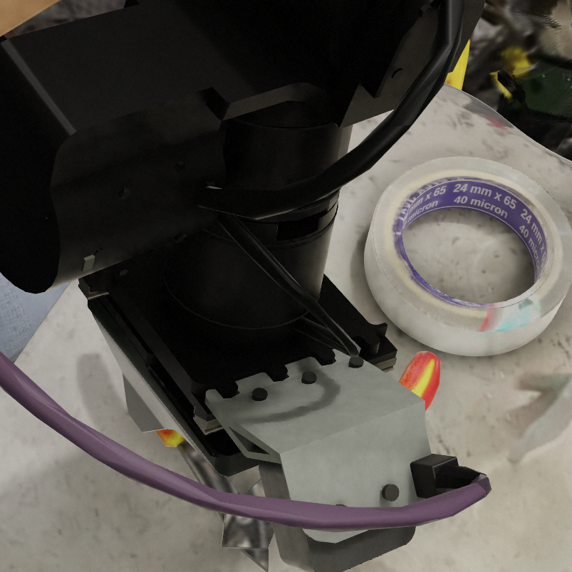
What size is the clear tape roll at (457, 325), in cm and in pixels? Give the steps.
True size ≈ 10.1 cm
Opposite edges: (374, 209), (561, 302)
Size in pixels = √((561 − 374)² + (302 − 209)²) = 209 px
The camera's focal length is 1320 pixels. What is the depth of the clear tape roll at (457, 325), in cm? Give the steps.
Distance = focal length × true size / size in pixels = 1320 × 10.1 / 209 = 63.8 cm
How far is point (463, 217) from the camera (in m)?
0.682
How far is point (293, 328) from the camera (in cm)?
46.7
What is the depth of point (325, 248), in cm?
45.6
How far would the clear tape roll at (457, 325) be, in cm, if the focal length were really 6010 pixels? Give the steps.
Distance = focal length × true size / size in pixels = 6010 × 10.1 / 209 = 290.4 cm
